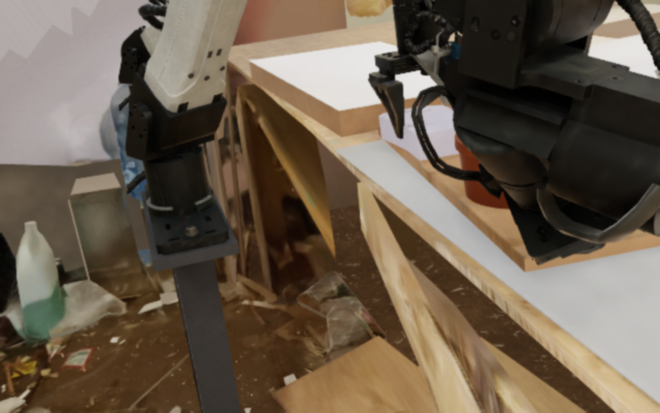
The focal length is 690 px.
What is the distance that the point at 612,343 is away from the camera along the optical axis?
0.451 metres

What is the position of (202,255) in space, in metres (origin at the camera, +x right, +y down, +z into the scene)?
(-0.120, 0.046, 0.647)

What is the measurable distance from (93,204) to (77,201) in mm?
46

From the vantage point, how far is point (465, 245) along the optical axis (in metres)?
0.610

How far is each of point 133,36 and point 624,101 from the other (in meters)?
0.877

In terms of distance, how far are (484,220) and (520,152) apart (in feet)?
0.838

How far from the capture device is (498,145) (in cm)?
37.8

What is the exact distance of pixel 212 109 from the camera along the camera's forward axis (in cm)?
66.2

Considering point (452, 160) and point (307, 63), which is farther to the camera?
point (307, 63)

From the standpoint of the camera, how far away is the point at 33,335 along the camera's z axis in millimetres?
2046

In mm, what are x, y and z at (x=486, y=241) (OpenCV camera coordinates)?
(140, 31, 613)

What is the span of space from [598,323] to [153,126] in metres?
0.424

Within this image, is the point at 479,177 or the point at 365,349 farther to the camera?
the point at 365,349

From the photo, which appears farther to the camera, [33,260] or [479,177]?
[33,260]

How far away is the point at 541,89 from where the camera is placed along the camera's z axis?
37.1 cm

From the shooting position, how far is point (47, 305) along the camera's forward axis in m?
2.032

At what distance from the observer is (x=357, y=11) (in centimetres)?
218.1
